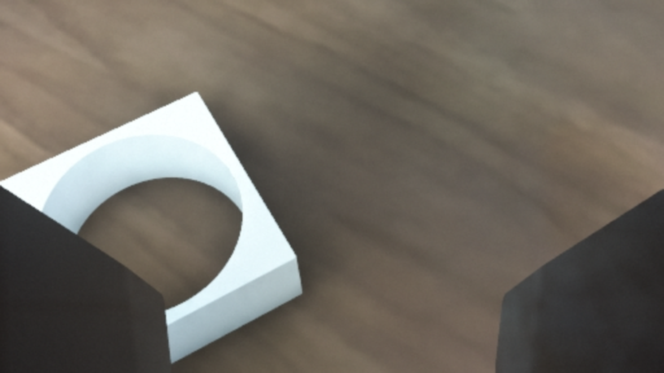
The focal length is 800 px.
Report the depth value at the spot at pixel x=533, y=51. In centimetres, please. 30.8
I want to know how far the spot at pixel x=440, y=157 is from the camera. In centimetres, please. 28.6
What's the camera depth reading for the spot at pixel x=523, y=347? In centimetres, please. 8.4
Estimate, in the real 3D scene, the distance from the spot at pixel x=488, y=307 to the spot at pixel x=210, y=189. In centimetres, please. 10.4
If you measured straight from the spot at pixel x=533, y=51 to the spot at pixel x=534, y=39 with a ruler, what would you get? In centimetres, please. 0.6
what is distance of the spot at pixel x=534, y=39 to the camera
In centimetres, please. 31.1
Find the distance between the spot at pixel x=440, y=157 and the spot at pixel x=523, y=347. In centimetres, please. 20.5
